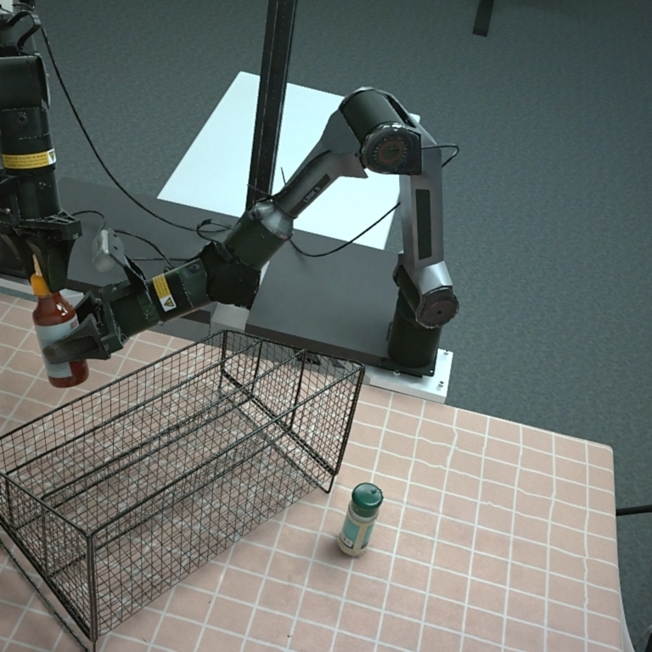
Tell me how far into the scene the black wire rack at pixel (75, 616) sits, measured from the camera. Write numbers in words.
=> ninety-one centimetres
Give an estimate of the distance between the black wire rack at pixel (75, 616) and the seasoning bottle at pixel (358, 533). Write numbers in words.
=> thirty-three centimetres
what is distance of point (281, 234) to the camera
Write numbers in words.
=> one hundred three centimetres
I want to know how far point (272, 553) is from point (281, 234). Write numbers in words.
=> thirty-eight centimetres
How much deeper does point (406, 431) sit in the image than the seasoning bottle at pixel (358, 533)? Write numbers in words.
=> nineteen centimetres
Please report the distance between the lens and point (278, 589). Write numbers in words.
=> one hundred two centimetres
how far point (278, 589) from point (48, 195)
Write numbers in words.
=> fifty-two centimetres
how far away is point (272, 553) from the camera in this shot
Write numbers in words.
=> one hundred six centimetres
